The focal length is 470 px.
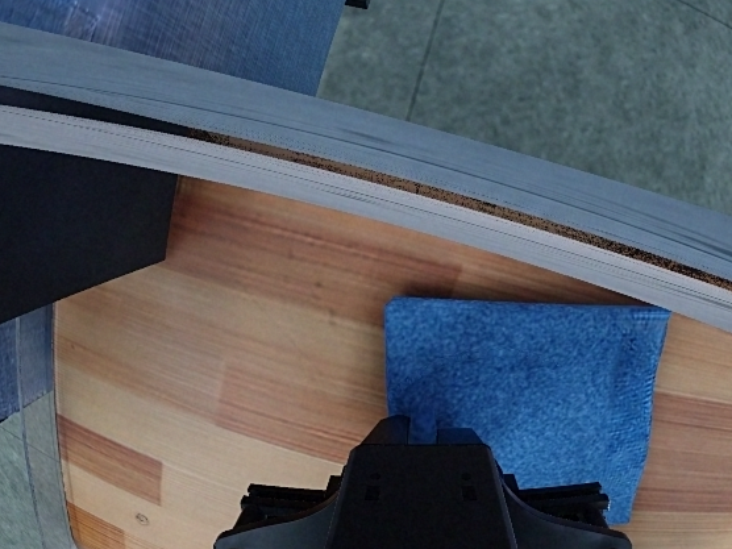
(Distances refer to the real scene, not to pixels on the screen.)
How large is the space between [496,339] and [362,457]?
7.7cm

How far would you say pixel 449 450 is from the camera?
8.6 centimetres

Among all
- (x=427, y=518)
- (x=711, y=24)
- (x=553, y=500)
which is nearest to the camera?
(x=427, y=518)

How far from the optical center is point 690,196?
2.016ft

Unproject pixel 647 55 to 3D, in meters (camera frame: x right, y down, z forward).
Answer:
(0.437, -0.348, 0.582)

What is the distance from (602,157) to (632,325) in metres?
0.582

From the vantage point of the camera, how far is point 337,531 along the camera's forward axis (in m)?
0.064

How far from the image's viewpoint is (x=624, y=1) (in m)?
0.570

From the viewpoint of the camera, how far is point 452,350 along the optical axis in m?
0.149

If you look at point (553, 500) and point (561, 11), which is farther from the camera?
point (561, 11)

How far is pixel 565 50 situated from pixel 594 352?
62.3 cm

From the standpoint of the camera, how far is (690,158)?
603mm

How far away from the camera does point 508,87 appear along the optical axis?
0.622m

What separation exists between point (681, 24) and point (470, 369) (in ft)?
2.529

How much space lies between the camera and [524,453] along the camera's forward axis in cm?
16.0

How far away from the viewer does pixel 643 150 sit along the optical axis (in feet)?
2.009

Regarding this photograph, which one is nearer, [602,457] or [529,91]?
[602,457]

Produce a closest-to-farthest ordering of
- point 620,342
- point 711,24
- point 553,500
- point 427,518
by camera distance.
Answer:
point 427,518 < point 553,500 < point 620,342 < point 711,24

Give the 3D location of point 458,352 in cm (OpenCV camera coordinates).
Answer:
(3.0, 2.6, 14.9)

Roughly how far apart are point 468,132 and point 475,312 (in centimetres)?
55.2

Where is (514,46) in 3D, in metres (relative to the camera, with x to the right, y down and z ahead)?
(0.214, -0.340, 0.609)

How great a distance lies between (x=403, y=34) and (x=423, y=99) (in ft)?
0.346

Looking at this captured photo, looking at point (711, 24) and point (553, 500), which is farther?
point (711, 24)
